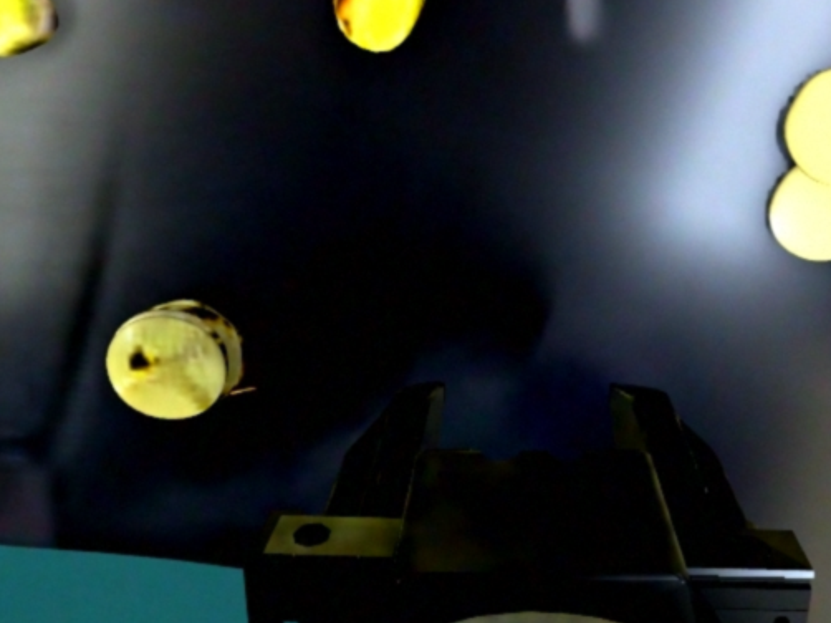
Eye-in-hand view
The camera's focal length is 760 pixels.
is it lined up with the spot at column 605, row 388 within 0.66 in or not
Yes or no? No.
How far must the end effector travel sideways and vertically to aim directly at the spot at column 679, row 214 in inches? A rough figure will do. For the TCP to aim directly at the spot at column 679, row 214, the required in-plane correction is 2 in right and 1 in up.
